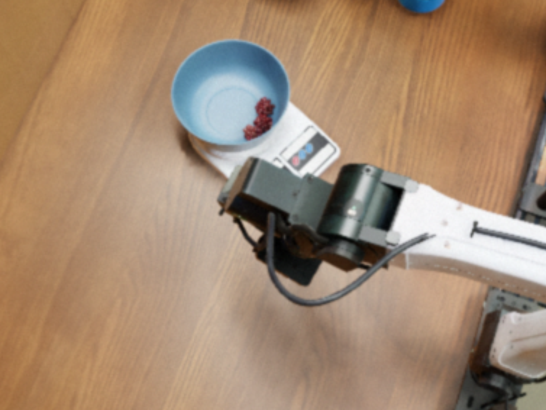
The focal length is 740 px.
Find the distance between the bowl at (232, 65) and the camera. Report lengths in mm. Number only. 1106
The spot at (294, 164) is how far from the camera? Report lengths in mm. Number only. 1090
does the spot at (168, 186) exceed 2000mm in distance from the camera no
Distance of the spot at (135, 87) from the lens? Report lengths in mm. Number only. 1158
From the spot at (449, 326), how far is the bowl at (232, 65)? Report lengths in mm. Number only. 491
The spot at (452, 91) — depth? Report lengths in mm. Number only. 1150
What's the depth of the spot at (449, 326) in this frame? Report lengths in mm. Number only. 1027
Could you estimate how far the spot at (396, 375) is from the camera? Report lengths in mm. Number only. 1004
